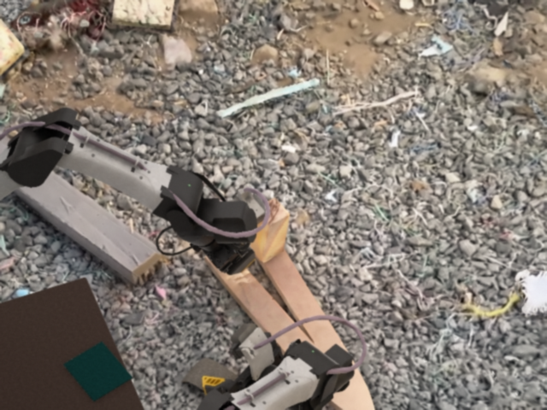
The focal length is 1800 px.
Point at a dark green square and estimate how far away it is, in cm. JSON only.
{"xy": [97, 366], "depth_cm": 267.0}
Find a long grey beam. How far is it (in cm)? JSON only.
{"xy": [85, 225], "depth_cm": 320.6}
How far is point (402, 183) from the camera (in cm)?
334.9
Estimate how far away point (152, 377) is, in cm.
305.6
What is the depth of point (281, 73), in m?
3.505
